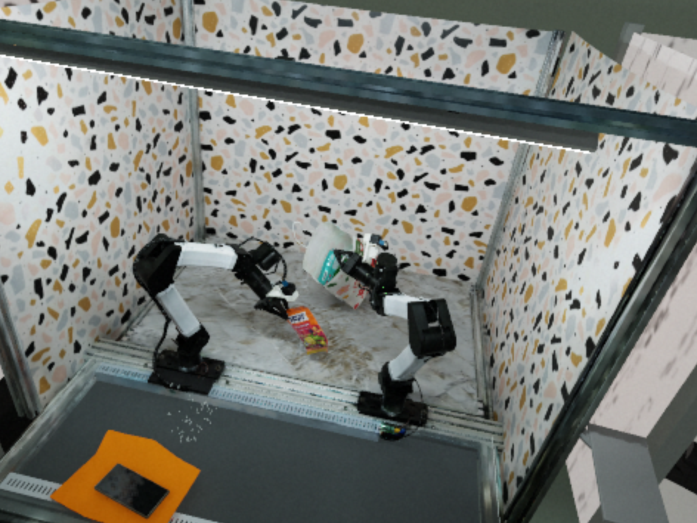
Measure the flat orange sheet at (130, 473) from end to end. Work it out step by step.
Real span ≈ 21.8 cm
Opposite edges: (100, 522), (152, 440)
Span in the image = √((152 − 100)² + (522 − 440)²) = 97 px
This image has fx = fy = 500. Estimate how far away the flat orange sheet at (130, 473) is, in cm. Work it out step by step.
Distance = focal length × real span ÷ span in the image = 500 × 21.8 ÷ 97 = 112.4 cm
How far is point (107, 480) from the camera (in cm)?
115.9
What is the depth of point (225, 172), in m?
2.005
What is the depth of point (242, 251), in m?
1.384
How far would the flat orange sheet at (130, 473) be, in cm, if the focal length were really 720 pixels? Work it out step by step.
Distance = focal length × real span ÷ span in the image = 720 × 21.8 ÷ 97 = 161.8 cm
